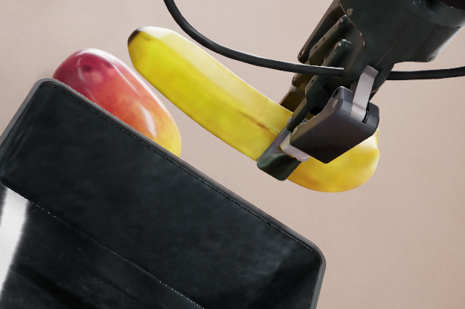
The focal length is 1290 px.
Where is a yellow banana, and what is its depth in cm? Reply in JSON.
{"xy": [173, 65], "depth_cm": 81.0}
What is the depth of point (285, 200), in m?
1.121
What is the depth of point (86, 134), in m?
0.914
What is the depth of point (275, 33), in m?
1.299
